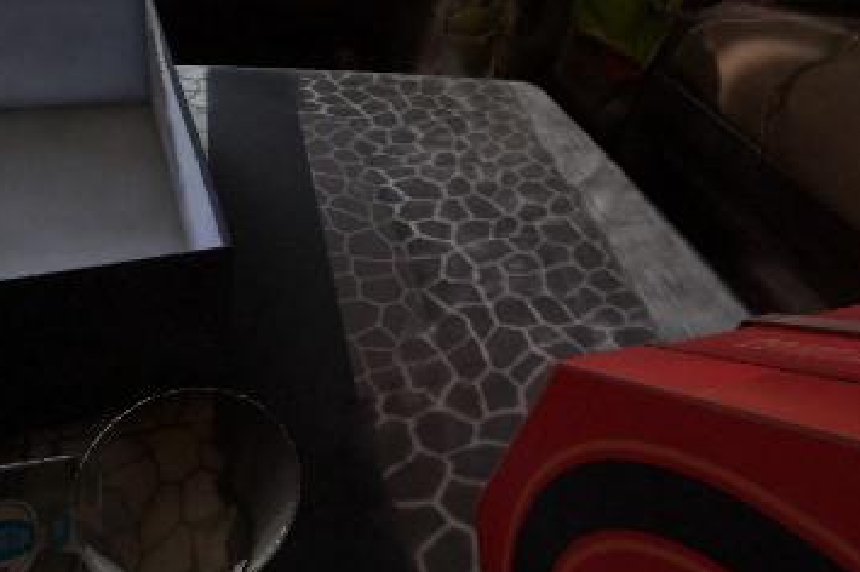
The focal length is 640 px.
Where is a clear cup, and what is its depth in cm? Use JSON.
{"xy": [228, 502], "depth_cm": 33.0}
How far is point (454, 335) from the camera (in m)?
0.450
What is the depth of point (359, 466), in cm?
36.4
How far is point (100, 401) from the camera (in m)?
0.351
